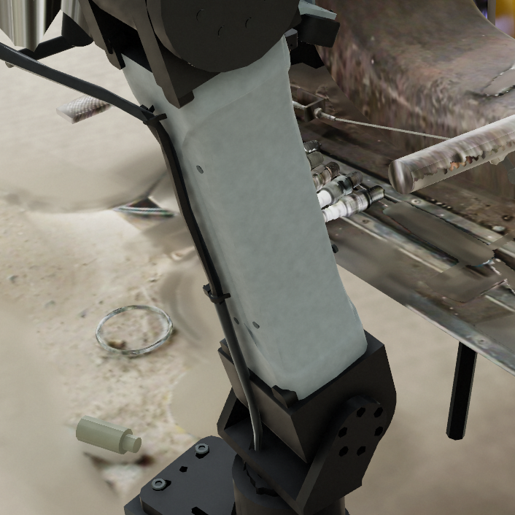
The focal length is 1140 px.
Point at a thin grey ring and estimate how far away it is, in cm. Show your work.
Location: (168, 332)
Edges: (96, 330), (172, 330)
Apparent size = 172 - 96 = 76 px
Actual size ≈ 8.5 cm
Depth = focal length * actual size / apparent size = 1140 * 8.5 / 76 = 127.5 cm
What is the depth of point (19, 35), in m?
1.217
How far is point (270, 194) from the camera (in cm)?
50.0
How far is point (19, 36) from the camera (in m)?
1.219
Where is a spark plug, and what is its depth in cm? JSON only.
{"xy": [338, 209], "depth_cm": 95.6}
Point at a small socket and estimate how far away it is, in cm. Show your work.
Location: (97, 428)
Edges: (77, 426), (140, 446)
Apparent size = sqrt((140 - 77)^2 + (446 - 426)^2) = 66 px
Actual size ≈ 6.6 cm
Depth = focal length * actual size / apparent size = 1140 * 6.6 / 66 = 114.0 cm
